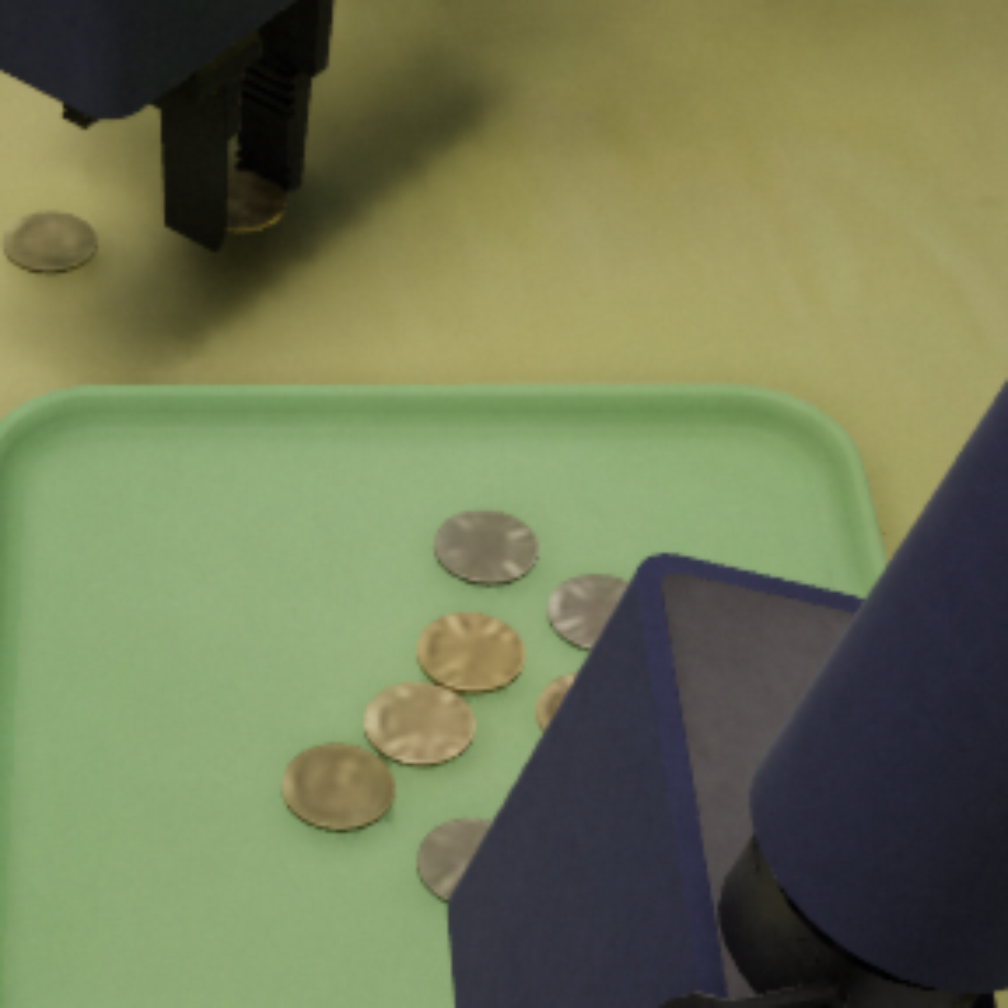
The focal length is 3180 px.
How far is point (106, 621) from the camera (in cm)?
70.6
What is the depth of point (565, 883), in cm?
48.7
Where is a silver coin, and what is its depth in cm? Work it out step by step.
Pixel: (505, 540)
Edges: (434, 549), (539, 549)
Span in pixels = 539 - 434 = 105 px
Actual span ~ 2.4 cm
Distance = focal length * actual span / span in pixels = 3180 * 2.4 / 105 = 72.7 cm
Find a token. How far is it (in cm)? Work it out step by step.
Pixel: (442, 649)
Edges: (416, 654), (525, 654)
Span in pixels = 525 - 416 = 109 px
Actual span ~ 2.4 cm
Distance = focal length * actual span / span in pixels = 3180 * 2.4 / 109 = 70.0 cm
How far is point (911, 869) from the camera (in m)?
0.40
